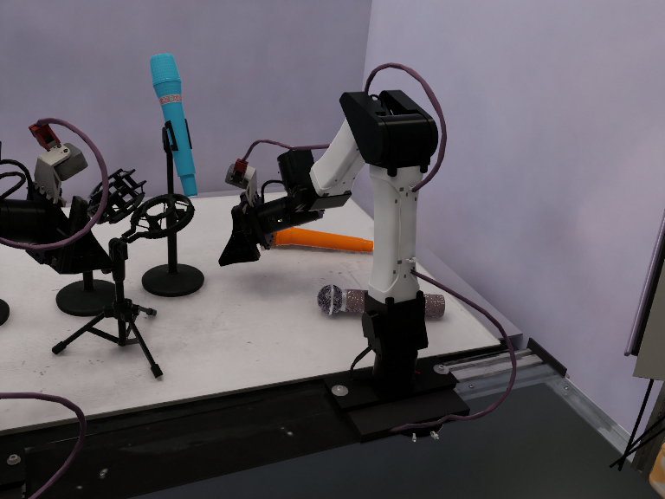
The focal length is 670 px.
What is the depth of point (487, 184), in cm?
128.2
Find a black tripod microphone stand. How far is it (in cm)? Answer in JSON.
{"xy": [118, 249], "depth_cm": 98.3}
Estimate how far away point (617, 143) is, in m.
0.988
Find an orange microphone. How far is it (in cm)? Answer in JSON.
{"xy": [287, 234], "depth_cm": 141.1}
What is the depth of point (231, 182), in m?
1.184
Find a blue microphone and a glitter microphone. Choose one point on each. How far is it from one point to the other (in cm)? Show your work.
Blue microphone: at (169, 86), depth ≈ 108.4 cm
Glitter microphone: at (332, 302), depth ≈ 118.8 cm
Offset in the image plane ≈ 44.4 cm
Depth offset = 118.8 − 108.4 = 10.4 cm
Distance = √(offset in the image plane² + depth offset²) = √(44.4² + 10.4²) = 45.6 cm
